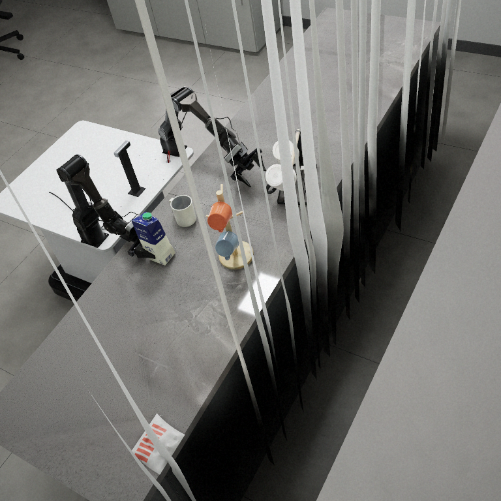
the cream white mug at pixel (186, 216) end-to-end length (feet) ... 0.4
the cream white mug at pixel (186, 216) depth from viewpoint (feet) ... 7.5
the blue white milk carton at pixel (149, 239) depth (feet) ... 7.0
